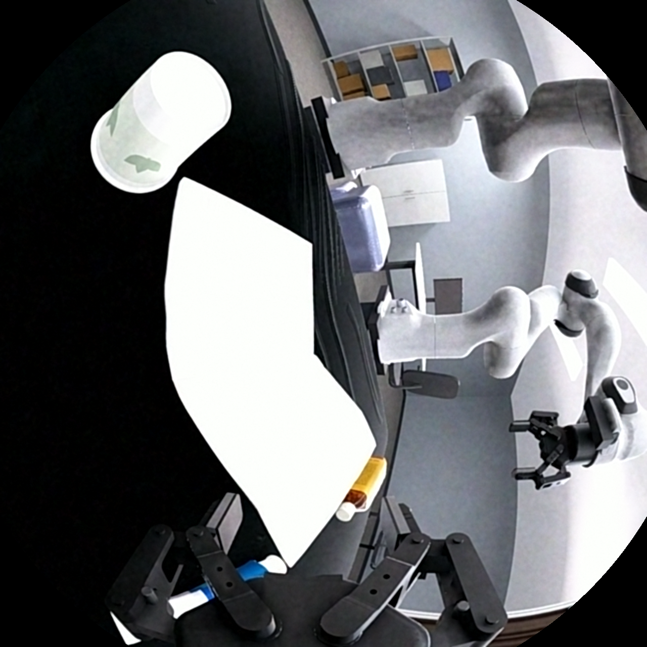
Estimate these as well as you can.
the point at (180, 275) ↔ the white folded sheet seen at (262, 401) distance: 4.6 inches
the point at (174, 311) ↔ the point at (151, 188) distance: 3.4 inches
the point at (269, 203) ↔ the point at (280, 239) distance: 1.7 inches
the point at (78, 293) ↔ the point at (170, 319) distance: 2.6 inches
depth of the white folded sheet seen at (262, 401): 8.0 inches
depth of the point at (174, 311): 6.1 inches
sensor-to-point at (180, 275) distance: 6.3 inches
